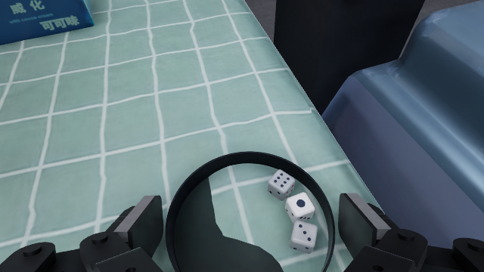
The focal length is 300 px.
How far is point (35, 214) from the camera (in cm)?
16.9
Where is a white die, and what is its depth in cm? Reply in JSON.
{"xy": [276, 187], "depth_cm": 15.9}
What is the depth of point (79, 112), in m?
0.218
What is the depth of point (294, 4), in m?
0.411
